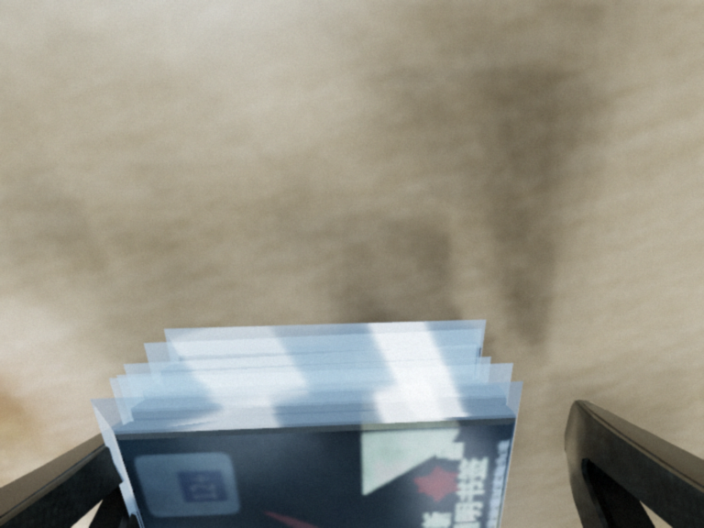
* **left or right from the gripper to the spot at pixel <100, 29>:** left
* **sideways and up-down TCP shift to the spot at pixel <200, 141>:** 33 millimetres to the left and 63 millimetres up
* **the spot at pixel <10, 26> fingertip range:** 107 millimetres
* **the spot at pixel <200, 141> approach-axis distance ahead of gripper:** 15 millimetres
